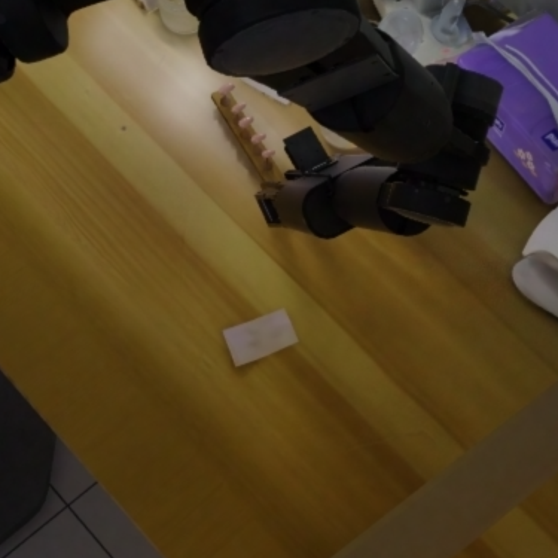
pixel column 30, row 441 observed depth (cm) ... 189.5
farther from viewpoint pixel column 29, row 499 vs the white paper rectangle at column 240, row 342 ... pixel column 29, row 499
pixel column 229, row 72 / pixel column 30, row 441 distance (cm) ... 136.0
depth reading for pixel column 232, row 328 (cm) ... 118.6
